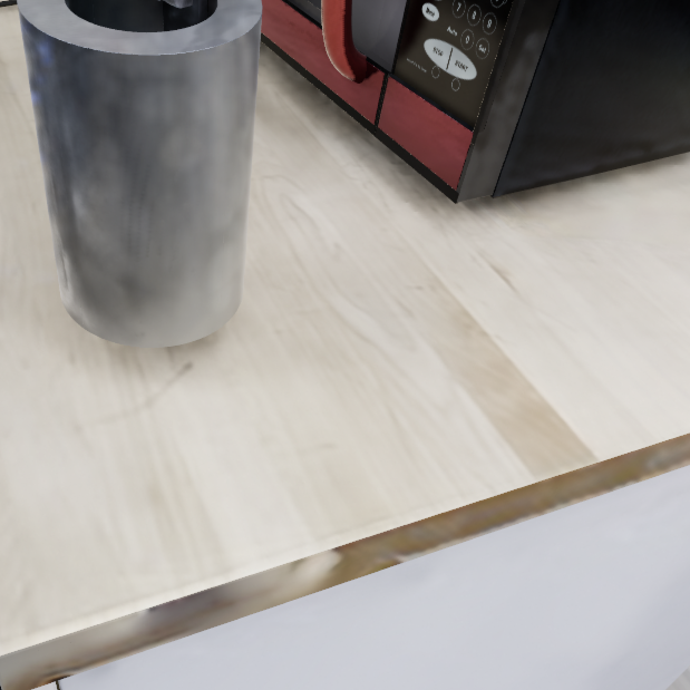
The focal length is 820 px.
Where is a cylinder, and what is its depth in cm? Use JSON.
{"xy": [172, 116], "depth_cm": 33.2}
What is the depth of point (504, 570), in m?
0.57
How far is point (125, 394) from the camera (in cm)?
44.7
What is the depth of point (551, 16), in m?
0.49
